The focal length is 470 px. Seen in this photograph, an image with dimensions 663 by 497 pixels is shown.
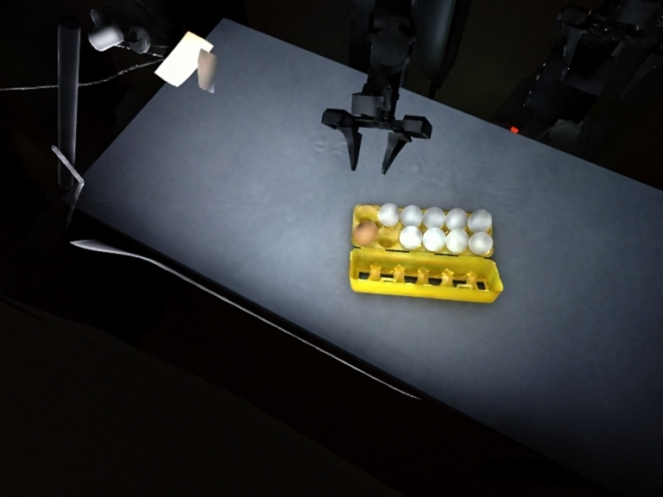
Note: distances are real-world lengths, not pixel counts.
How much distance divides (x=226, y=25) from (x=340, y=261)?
695mm

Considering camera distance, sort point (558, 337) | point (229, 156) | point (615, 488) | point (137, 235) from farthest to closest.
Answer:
point (229, 156), point (137, 235), point (558, 337), point (615, 488)

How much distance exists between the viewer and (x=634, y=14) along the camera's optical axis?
25.54 inches

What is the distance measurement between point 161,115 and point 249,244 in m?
0.39

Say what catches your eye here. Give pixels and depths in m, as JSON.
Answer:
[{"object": "white egg", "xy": [459, 242], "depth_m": 0.865}, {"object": "brown egg", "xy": [369, 229], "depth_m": 0.865}]

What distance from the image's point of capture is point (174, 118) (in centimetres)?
105.4

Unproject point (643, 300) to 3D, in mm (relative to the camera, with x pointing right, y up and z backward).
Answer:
(577, -97, -875)

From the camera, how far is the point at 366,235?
2.846 ft

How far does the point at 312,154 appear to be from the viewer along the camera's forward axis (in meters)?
1.01

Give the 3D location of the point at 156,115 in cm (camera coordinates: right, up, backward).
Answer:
(-39.1, 29.8, -105.8)

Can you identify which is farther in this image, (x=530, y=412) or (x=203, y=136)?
(x=203, y=136)

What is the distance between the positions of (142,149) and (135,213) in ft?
0.52

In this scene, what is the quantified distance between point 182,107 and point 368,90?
0.48m

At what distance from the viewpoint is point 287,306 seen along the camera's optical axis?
87.1 cm

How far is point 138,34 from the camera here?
1.581 ft

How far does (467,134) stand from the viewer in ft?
3.39

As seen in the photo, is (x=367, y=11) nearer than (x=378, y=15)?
No

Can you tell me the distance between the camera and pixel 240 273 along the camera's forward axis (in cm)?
89.9
